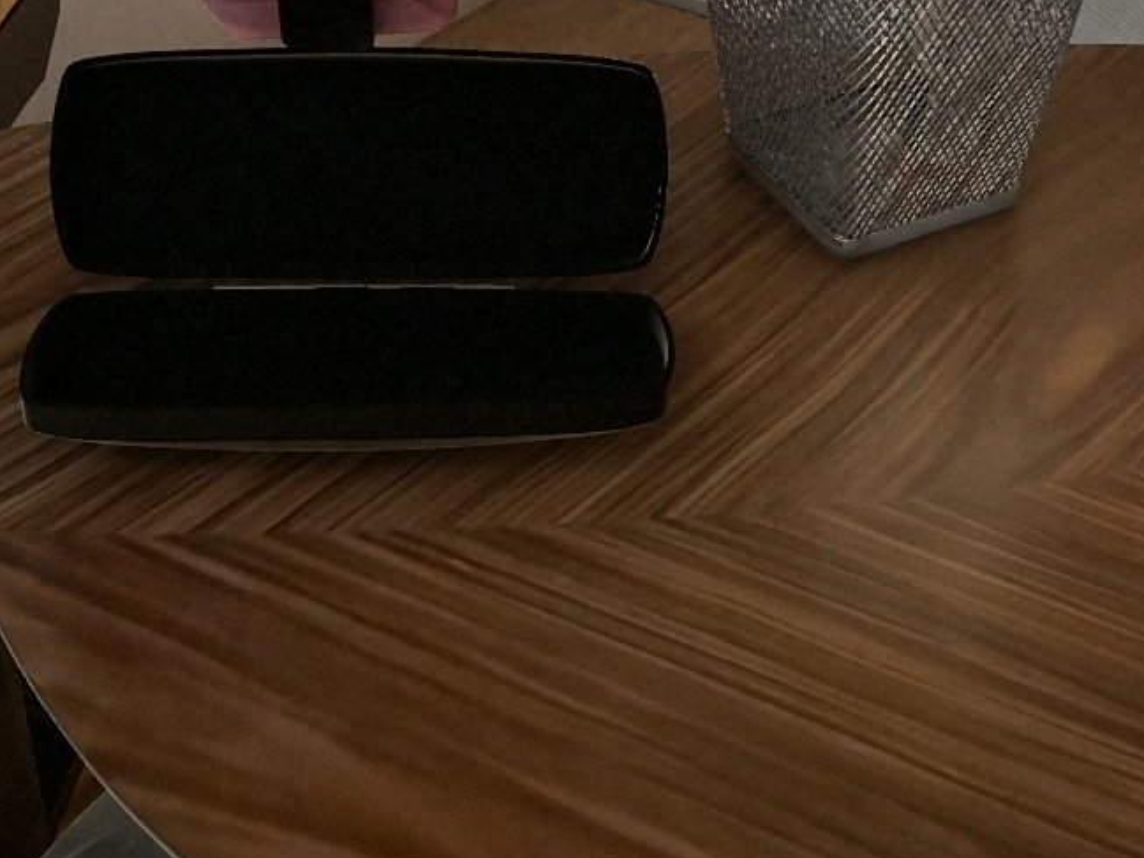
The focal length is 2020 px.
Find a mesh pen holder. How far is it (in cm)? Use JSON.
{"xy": [852, 203], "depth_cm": 56.5}
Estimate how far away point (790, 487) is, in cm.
50.3
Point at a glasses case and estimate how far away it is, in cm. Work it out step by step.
Pixel: (268, 168)
Edge pixels: (49, 163), (669, 163)
Size in the image = 669 − 49 = 620 px
Actual size ≈ 16.2 cm
Distance from the camera = focal length × actual size ÷ size in the image = 2020 × 16.2 ÷ 620 = 52.8 cm
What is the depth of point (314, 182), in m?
0.541
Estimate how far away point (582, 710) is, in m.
0.440
